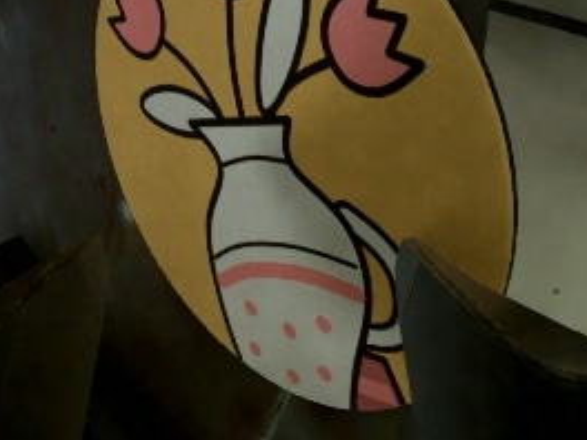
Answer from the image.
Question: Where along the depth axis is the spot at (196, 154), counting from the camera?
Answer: 8.4 inches

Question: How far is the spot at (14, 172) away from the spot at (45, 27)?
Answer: 4.1 inches

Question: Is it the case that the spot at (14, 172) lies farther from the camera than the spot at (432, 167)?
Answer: yes

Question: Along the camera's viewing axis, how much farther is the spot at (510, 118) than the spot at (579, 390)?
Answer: 34.3 inches

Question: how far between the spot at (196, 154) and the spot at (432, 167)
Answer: 3.4 inches

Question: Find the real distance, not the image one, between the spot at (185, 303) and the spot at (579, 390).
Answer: 8.2 inches

